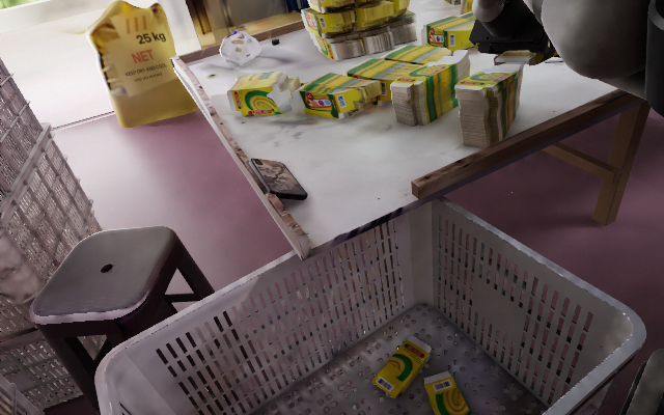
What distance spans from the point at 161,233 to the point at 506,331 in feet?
2.625

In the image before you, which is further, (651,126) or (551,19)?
(651,126)

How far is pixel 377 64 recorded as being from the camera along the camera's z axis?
1.059 m

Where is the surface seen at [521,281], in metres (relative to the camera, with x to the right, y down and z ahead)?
(0.293, 0.115, 0.661)

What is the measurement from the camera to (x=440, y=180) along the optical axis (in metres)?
0.720

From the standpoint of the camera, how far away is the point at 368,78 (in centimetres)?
100.2

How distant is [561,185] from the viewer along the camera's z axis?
5.546 ft

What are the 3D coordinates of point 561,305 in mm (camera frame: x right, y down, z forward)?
(328, 140, 609)

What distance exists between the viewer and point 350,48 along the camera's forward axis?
1.302 metres

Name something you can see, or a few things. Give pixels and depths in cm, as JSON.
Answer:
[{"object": "plastic crate", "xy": [135, 359], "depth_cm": 62.3}, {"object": "yellow box", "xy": [386, 377], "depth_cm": 81.5}]

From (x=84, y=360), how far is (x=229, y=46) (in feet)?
3.373

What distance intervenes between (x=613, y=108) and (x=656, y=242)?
0.804 m

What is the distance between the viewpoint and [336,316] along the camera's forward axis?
830mm

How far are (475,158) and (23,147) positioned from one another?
1.184 metres

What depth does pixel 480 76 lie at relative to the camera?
83.5cm

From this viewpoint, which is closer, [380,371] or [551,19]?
[551,19]

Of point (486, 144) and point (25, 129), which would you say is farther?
point (25, 129)

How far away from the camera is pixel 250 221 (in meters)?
1.832
